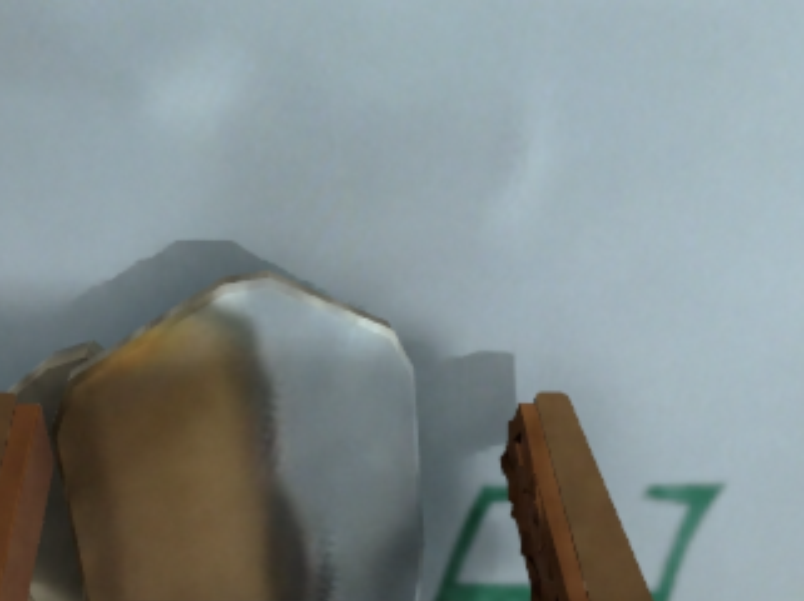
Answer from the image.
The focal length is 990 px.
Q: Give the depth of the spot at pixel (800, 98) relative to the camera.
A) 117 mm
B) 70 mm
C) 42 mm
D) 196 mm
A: A
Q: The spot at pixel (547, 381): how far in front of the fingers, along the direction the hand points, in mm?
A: 8 mm
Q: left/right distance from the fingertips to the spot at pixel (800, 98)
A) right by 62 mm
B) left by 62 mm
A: A
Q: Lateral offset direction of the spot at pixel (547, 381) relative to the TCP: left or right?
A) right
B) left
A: A
